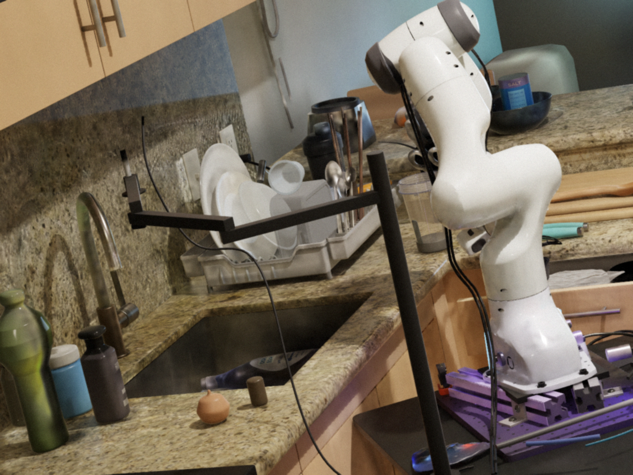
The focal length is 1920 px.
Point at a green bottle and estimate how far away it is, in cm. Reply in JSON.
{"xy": [34, 346], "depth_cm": 328.8}
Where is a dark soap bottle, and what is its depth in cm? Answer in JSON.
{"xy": [114, 400], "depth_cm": 340.7}
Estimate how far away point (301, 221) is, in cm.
299.0
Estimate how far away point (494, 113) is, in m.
4.464
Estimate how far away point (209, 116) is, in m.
4.463
